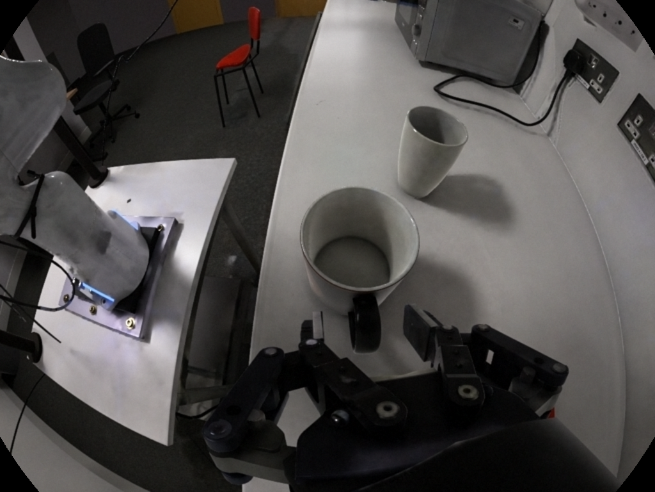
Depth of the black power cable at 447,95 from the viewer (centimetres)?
42.2cm
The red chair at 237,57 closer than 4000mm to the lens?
yes
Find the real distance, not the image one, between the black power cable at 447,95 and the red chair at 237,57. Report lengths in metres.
1.660m
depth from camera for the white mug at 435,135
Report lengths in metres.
0.283m
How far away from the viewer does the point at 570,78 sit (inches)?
11.9in
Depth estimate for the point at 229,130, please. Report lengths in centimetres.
171.1cm
